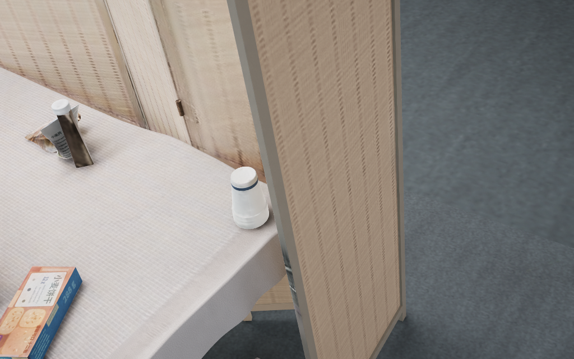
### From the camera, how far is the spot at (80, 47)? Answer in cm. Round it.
199

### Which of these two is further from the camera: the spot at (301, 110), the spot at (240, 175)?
spot at (240, 175)

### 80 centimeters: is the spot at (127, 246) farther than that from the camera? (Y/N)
Y

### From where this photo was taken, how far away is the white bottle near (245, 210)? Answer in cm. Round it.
132

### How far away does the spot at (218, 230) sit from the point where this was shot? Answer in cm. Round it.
136

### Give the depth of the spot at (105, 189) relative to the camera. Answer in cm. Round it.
152

